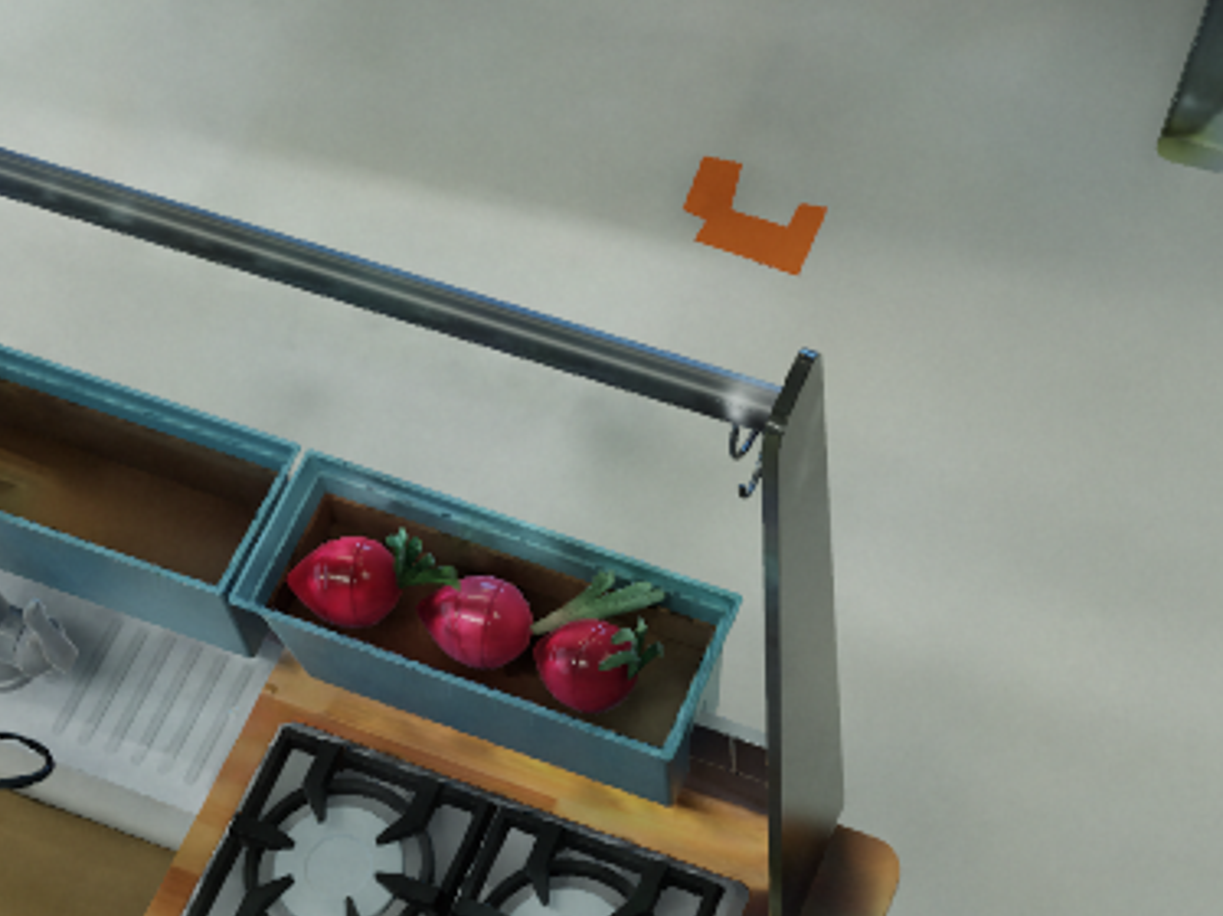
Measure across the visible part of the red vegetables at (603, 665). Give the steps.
Real size ≈ 5.1 cm
Endpoints: (567, 622), (627, 694)
Apparent size = √((627 - 567)² + (694 - 622)²) = 94 px
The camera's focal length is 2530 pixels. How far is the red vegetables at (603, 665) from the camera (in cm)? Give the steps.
Depth = focal length × real size / apparent size = 2530 × 5.1 / 94 = 137.3 cm
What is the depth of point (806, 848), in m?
1.377
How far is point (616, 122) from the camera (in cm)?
241.9
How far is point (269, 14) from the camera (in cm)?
251.7
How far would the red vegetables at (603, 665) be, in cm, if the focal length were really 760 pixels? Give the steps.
Depth = focal length × real size / apparent size = 760 × 5.1 / 94 = 41.2 cm
